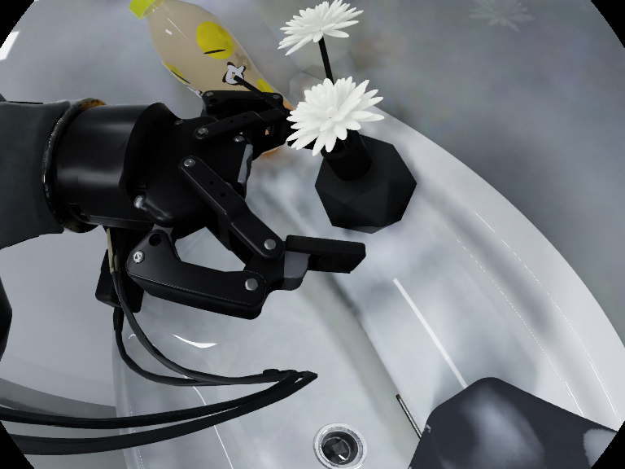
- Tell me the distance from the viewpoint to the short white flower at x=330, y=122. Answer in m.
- 0.077 meters
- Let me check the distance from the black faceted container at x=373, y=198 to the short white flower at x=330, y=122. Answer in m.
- 0.054 meters
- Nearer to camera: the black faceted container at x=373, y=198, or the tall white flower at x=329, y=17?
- the tall white flower
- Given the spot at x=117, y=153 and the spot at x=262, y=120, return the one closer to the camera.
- the spot at x=117, y=153
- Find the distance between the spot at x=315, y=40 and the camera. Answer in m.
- 0.077 meters
